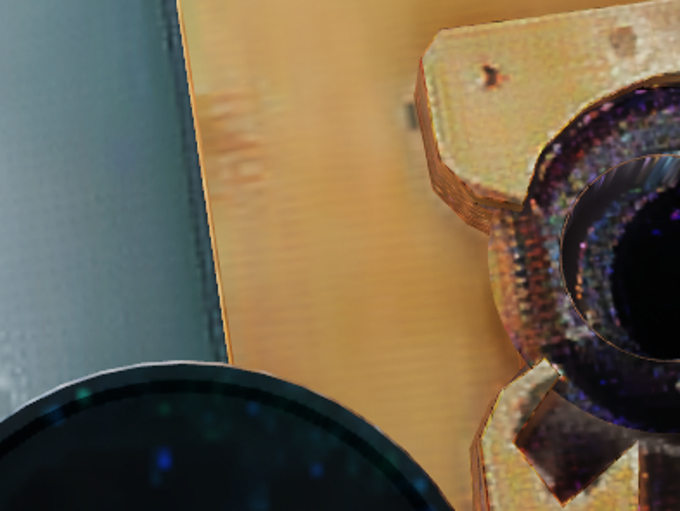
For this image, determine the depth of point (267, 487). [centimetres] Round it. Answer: 12 centimetres
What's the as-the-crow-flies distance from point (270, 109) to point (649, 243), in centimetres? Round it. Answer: 5 centimetres
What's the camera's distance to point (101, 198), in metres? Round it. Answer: 0.27 metres
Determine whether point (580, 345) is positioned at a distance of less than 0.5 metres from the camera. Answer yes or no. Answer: Yes
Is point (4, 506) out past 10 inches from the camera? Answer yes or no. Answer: No
